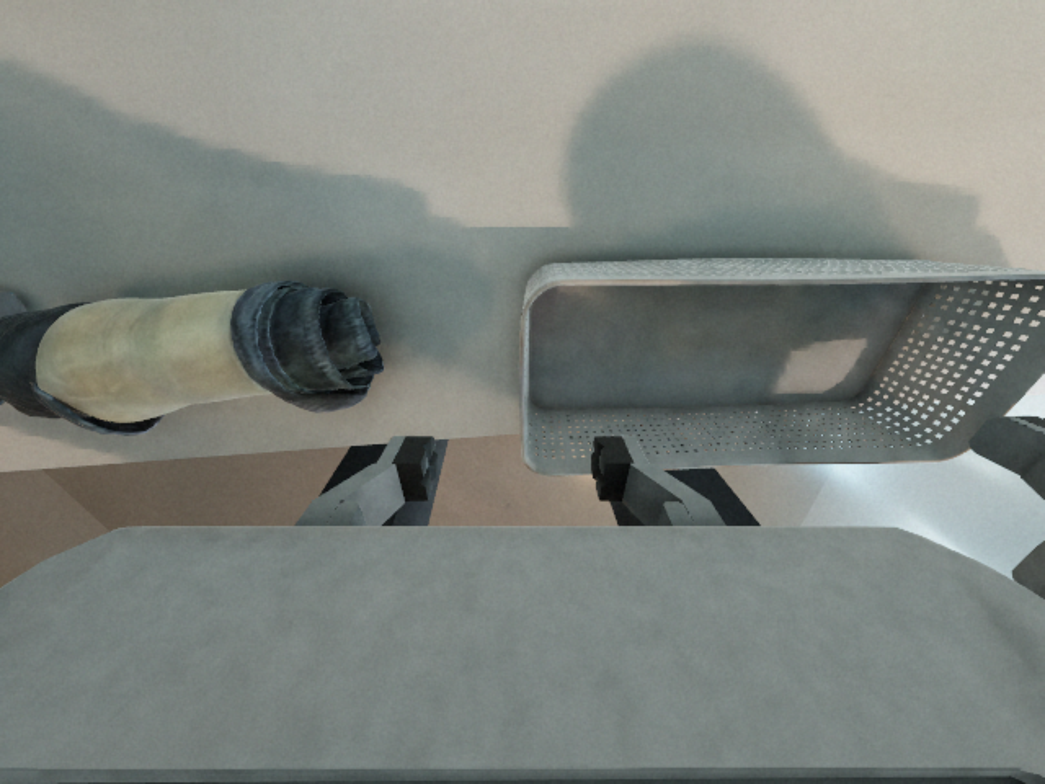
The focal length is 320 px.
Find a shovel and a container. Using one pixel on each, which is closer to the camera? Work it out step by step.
Shovel: at (87, 353), depth ≈ 12.9 cm
Container: at (680, 351), depth ≈ 19.8 cm
Comparison: 12.9 < 19.8
Closer to the camera: shovel
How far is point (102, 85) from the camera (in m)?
0.129
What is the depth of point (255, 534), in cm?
7.2
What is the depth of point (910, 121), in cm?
14.8
